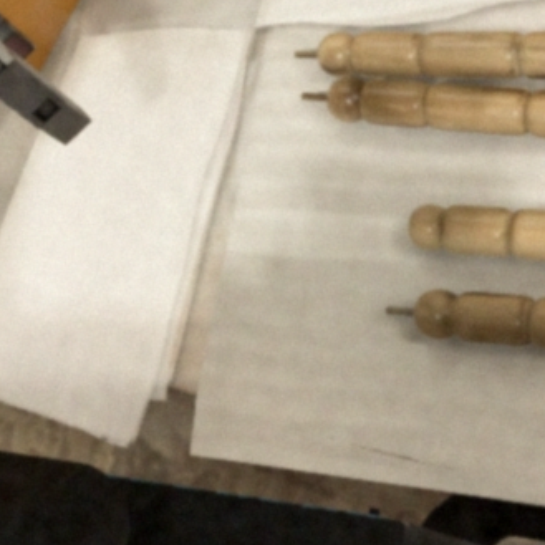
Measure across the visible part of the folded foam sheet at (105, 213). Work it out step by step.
Physical span: about 44.6 cm
Edge pixels: (38, 414), (167, 28)
Apparent span = sqrt((167 - 38)^2 + (414 - 28)^2) = 407 px
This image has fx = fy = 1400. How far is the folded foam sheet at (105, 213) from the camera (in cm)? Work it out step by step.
Distance = focal length * physical span / apparent span = 1400 * 44.6 / 407 = 153.4 cm
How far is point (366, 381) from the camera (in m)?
1.35
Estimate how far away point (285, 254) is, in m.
1.44
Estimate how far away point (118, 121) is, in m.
1.56
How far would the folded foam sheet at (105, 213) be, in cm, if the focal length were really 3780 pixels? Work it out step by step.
Distance = focal length * physical span / apparent span = 3780 * 44.6 / 407 = 414.2 cm
